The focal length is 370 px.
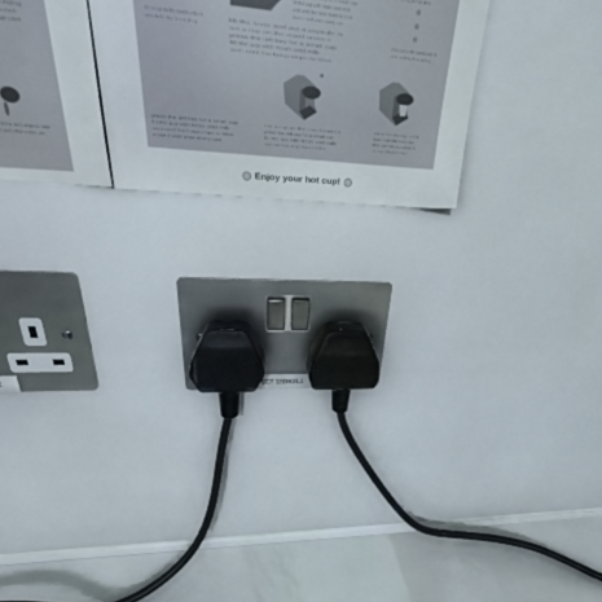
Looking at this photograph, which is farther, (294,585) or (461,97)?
(294,585)

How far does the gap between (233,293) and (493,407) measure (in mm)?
238

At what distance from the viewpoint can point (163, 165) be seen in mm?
225

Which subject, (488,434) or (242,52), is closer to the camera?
(242,52)

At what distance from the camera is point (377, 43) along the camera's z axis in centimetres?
21.1

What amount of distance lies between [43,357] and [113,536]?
176mm

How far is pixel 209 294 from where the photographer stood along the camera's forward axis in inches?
9.92

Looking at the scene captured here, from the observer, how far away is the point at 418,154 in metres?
0.231

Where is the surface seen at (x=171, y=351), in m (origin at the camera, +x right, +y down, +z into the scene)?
(-0.090, 0.036, 0.266)

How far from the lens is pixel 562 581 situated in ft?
0.978

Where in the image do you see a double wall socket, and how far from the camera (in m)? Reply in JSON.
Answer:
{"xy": [25, 333], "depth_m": 0.251}

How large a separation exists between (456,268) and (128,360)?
0.240 meters

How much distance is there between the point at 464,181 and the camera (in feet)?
0.789

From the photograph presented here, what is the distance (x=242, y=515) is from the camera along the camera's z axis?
325 mm

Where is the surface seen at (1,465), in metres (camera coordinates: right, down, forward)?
(-0.222, 0.123, 0.287)

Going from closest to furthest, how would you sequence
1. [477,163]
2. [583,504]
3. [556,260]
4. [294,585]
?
[477,163]
[556,260]
[294,585]
[583,504]

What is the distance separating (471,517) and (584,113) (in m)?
0.357

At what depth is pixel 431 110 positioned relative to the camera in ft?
0.735
